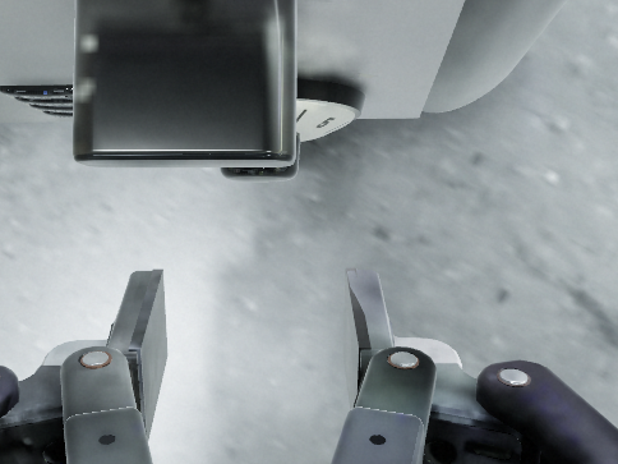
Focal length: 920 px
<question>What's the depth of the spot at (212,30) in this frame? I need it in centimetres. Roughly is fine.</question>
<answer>It's roughly 13 centimetres from the lens.</answer>
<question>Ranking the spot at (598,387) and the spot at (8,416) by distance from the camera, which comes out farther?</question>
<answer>Looks like the spot at (598,387).</answer>
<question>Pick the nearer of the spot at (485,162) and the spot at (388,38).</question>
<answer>The spot at (388,38) is closest.</answer>
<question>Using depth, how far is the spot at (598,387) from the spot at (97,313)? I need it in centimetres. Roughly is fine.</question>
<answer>About 15 centimetres, straight-line.</answer>
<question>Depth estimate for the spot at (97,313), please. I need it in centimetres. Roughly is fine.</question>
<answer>Approximately 28 centimetres.</answer>
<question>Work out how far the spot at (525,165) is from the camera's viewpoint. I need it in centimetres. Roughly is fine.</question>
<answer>About 27 centimetres from the camera.</answer>
